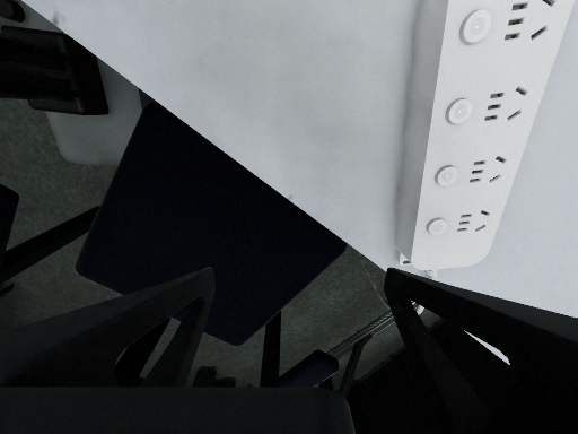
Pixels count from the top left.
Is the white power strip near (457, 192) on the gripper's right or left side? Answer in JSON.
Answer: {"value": "right"}
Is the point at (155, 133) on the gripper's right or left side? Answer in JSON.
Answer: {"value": "left"}
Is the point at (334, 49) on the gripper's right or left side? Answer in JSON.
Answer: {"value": "right"}
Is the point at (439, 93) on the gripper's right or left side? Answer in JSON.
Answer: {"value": "right"}
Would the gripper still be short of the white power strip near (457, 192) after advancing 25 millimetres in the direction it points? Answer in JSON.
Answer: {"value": true}
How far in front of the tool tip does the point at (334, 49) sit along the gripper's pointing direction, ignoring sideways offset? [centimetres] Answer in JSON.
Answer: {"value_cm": 8.2}
